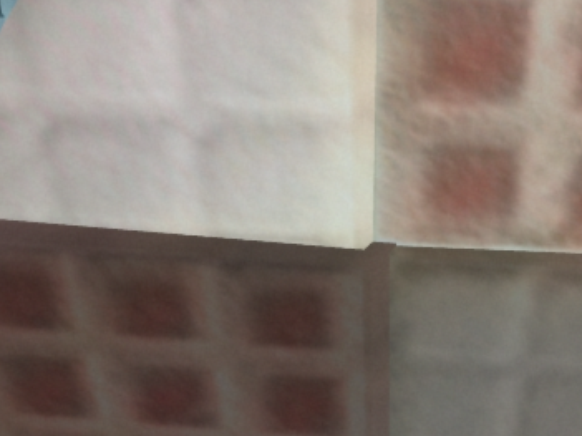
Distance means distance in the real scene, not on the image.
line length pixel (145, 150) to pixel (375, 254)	0.036 m.
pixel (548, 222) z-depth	0.154 m.
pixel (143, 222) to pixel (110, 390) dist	0.038 m.
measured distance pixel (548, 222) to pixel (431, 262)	0.018 m.
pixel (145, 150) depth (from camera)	0.157 m.
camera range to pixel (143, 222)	0.165 m.
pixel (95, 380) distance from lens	0.188 m.
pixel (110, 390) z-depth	0.189 m.
